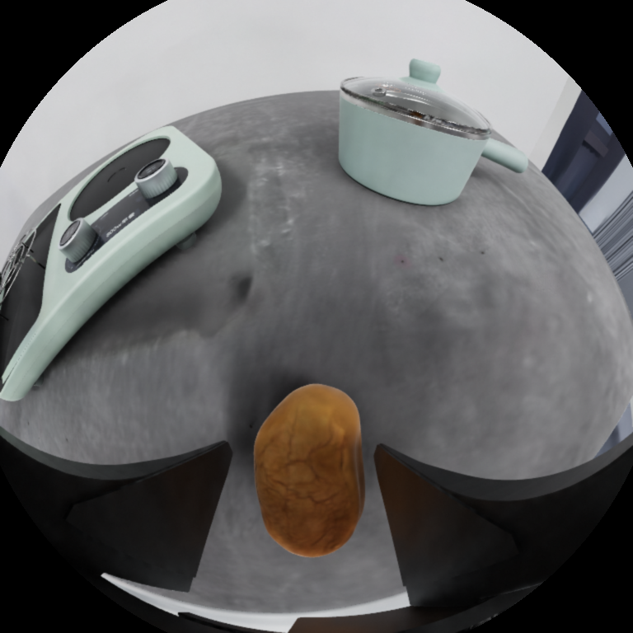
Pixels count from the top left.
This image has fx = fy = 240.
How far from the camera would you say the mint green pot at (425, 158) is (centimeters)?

approximately 15.6cm

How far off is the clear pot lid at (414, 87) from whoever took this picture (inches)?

approximately 5.0in

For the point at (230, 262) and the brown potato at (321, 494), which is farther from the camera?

the point at (230, 262)

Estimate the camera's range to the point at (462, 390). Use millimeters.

approximately 140mm

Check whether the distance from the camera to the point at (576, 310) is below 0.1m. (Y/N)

N

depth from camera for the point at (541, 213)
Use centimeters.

approximately 22.4cm

